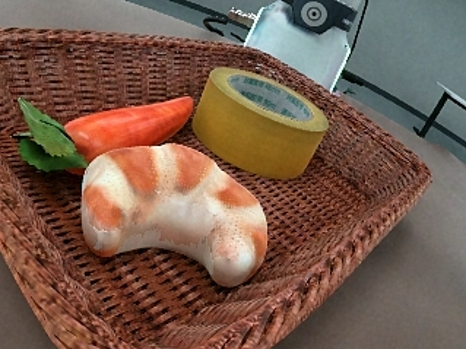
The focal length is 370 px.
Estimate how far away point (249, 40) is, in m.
0.521
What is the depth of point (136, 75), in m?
0.292
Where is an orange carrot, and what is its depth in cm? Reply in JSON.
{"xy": [59, 139], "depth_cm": 17.8}
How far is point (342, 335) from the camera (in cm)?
20.3
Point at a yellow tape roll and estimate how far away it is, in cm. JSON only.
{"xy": [278, 129], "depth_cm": 26.8}
